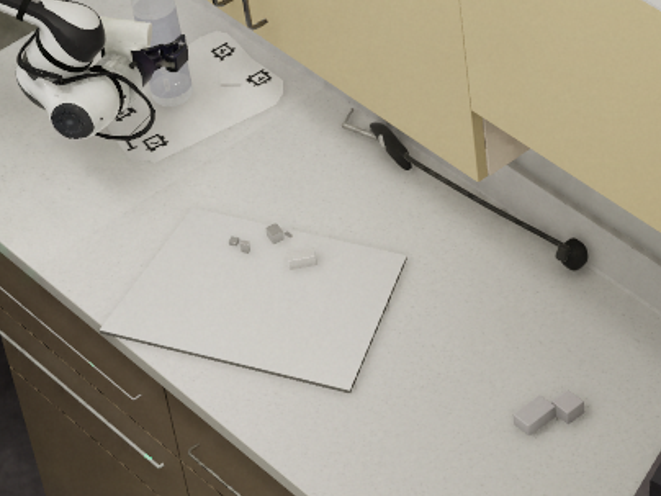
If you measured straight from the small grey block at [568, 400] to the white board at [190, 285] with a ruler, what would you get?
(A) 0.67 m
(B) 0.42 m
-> (A) 0.67 m
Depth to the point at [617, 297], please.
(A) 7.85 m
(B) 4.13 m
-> (B) 4.13 m
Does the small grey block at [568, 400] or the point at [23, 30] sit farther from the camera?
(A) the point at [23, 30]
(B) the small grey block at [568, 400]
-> (A) the point at [23, 30]
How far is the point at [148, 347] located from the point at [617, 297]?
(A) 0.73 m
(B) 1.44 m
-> (A) 0.73 m
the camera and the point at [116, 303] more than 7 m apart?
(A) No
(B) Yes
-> (A) No
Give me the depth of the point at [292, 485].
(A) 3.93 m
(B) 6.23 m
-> (A) 3.93 m
